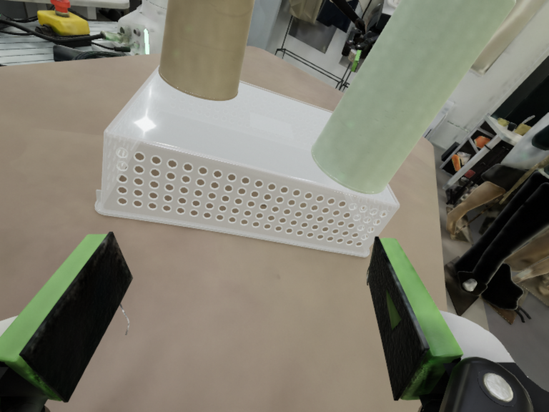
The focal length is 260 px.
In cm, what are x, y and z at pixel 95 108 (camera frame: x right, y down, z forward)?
(-22.4, -12.2, 33.0)

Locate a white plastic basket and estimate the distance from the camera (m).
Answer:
(264,138), 0.266 m

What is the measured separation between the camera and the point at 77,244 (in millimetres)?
205

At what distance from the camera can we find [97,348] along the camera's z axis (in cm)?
16.4

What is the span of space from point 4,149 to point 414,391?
0.347 meters

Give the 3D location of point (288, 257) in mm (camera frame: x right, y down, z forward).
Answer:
(14, 53, 268)

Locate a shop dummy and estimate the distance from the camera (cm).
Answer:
(521, 222), 141.5 cm

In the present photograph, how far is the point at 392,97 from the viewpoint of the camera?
0.653ft

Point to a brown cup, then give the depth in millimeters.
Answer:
(211, 46), 244 millimeters

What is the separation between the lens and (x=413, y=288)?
6.7cm

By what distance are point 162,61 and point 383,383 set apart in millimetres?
355

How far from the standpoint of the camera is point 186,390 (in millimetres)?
165

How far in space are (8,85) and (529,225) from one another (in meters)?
1.987

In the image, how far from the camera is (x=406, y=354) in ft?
0.208

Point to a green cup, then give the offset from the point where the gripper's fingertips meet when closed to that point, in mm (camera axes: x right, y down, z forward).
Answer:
(362, 140), offset (84, -65, 121)

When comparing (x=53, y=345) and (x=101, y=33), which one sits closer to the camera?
(x=53, y=345)

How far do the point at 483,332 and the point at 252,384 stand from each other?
0.534ft

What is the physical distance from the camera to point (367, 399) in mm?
198

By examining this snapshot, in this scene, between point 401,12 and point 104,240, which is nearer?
point 104,240

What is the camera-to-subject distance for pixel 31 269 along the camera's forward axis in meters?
0.182

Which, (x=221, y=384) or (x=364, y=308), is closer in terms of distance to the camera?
(x=221, y=384)
